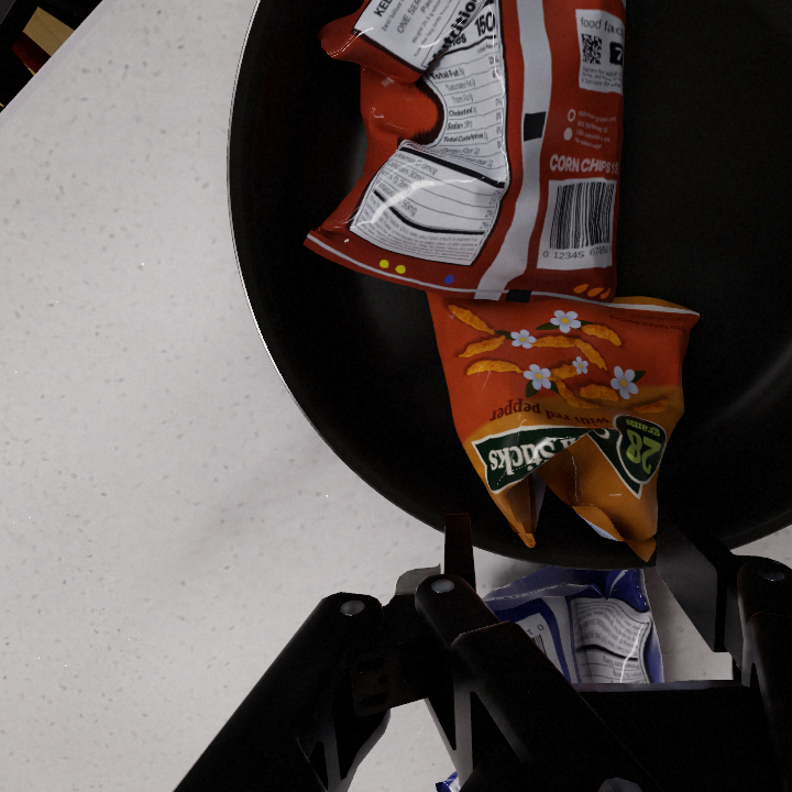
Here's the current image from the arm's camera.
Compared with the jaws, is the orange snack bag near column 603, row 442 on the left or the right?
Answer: Right, I think.
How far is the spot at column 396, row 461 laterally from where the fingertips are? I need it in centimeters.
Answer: I'd say 5.5 cm to the left.
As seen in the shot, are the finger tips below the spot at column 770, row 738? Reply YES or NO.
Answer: NO.
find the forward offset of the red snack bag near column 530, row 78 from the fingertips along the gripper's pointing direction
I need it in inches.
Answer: Roughly 1.8 in ahead of the tips.
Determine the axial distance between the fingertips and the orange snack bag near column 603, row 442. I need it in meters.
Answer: The orange snack bag near column 603, row 442 is 0.038 m ahead.
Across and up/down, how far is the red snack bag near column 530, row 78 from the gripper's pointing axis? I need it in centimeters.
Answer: The gripper should go 0.6 cm to the left and 13.9 cm up.
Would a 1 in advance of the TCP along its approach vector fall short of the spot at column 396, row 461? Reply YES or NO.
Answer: YES
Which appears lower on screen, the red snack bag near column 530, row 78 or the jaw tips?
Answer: In the image, the jaw tips appear lower than the red snack bag near column 530, row 78.
